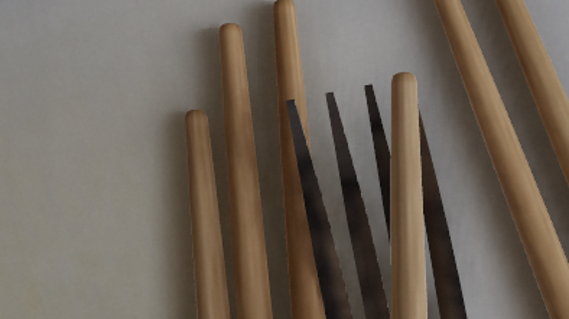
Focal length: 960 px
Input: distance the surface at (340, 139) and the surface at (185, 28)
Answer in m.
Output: ~0.034 m.
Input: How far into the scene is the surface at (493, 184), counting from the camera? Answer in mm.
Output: ~156 mm.
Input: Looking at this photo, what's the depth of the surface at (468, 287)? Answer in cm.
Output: ~15.7 cm.
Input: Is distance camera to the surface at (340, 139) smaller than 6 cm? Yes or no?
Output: No.
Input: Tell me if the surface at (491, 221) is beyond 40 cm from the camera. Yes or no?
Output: No.
